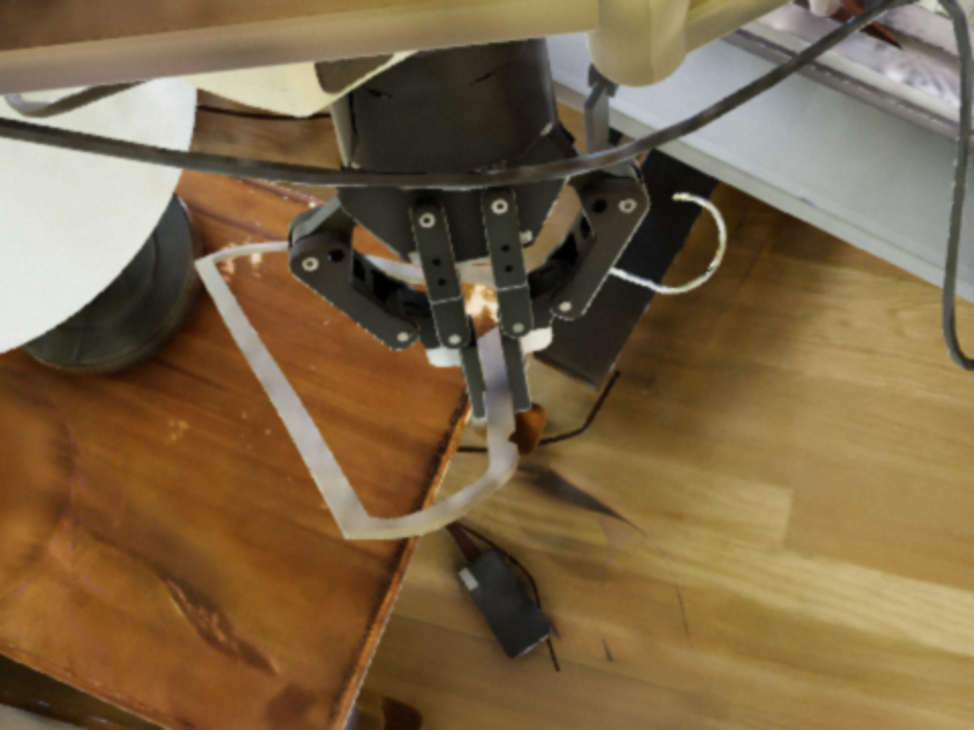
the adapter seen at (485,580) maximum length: 0.099 m.
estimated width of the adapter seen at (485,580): 0.047 m.
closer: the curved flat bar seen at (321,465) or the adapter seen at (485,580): The curved flat bar.
